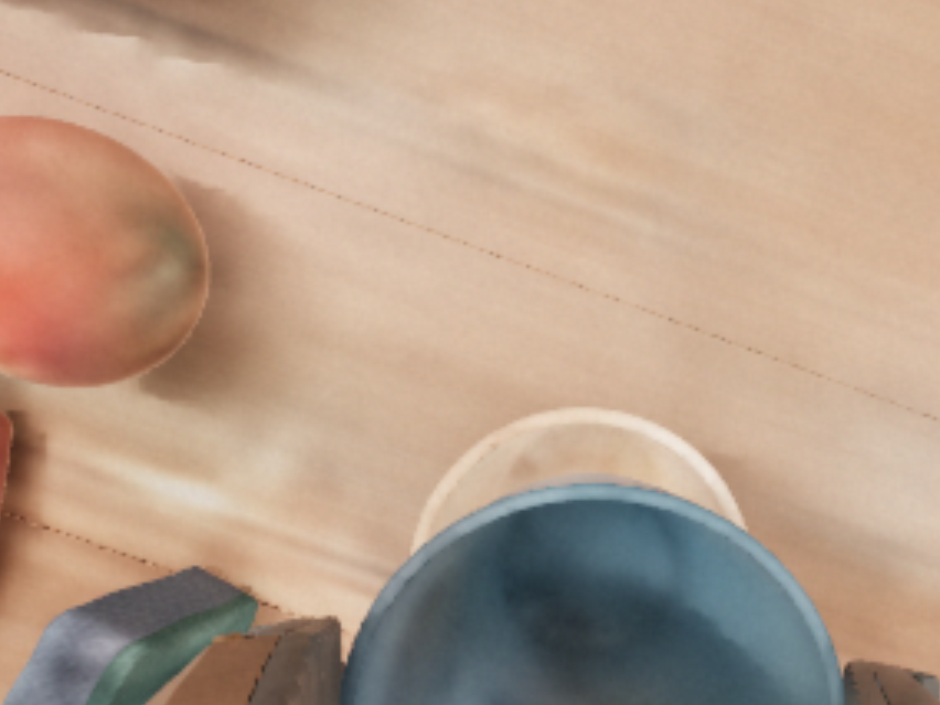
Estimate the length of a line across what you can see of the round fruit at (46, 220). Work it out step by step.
True span ~ 7.6 cm
Endpoints: (46, 116), (46, 383)
Span in pixels = 383 - 116 = 267 px
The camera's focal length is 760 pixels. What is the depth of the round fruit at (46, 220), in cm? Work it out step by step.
Depth = focal length * true span / span in pixels = 760 * 7.6 / 267 = 21.6 cm
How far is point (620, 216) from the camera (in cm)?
27.6
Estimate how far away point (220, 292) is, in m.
0.278
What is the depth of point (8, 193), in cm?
20.0
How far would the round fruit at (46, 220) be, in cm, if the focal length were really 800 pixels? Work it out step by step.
Depth = focal length * true span / span in pixels = 800 * 7.6 / 267 = 22.8 cm
